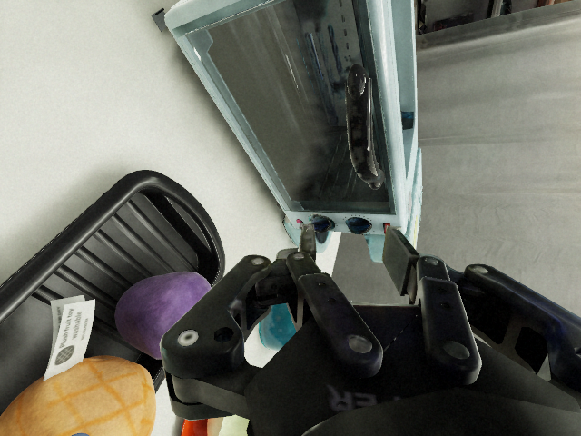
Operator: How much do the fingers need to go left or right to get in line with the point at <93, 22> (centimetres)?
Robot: 19.3 cm left
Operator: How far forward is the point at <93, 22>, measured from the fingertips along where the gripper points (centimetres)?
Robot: 8.4 cm
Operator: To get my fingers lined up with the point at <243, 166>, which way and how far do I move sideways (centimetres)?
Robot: 11.4 cm left
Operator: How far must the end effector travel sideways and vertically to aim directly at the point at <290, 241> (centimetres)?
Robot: 5.4 cm left; 14.9 cm down
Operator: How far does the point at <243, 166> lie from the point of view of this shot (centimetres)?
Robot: 38.0 cm
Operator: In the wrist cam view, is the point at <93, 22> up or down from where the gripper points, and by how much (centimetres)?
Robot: 14.0 cm up
